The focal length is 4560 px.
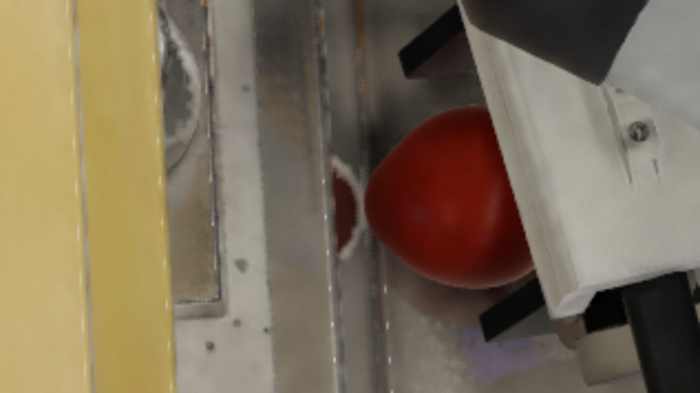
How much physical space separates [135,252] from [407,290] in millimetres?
322

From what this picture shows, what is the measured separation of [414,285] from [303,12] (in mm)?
87

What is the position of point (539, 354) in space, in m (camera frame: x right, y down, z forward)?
(0.045, 0.037, 1.080)

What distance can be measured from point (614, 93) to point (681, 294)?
4.0 centimetres

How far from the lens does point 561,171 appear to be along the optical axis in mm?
850

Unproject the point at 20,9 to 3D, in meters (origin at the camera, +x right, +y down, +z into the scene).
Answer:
(-0.043, -0.024, 0.594)

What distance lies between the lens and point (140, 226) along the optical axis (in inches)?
30.21

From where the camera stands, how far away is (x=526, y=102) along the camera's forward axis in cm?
85.3

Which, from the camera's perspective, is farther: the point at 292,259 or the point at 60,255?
the point at 292,259

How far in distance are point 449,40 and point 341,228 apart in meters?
0.049

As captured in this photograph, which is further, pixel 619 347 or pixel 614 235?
pixel 619 347

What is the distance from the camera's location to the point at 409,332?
1.082 meters

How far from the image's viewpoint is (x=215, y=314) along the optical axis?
1012mm

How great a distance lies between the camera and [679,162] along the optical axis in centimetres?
85.4

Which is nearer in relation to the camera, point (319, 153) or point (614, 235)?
point (614, 235)

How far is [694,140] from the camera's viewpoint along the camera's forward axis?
0.855 metres

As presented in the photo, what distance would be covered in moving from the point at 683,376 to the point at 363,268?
0.230 meters

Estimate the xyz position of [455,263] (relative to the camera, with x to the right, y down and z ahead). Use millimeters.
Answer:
(24, 16, 1052)

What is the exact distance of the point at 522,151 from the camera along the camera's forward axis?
0.853m

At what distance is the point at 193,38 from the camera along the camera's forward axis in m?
1.012

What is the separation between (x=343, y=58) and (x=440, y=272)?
0.184ft

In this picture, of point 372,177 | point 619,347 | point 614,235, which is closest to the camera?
point 614,235

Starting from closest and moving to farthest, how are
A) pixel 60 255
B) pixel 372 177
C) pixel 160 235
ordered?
pixel 60 255 → pixel 160 235 → pixel 372 177
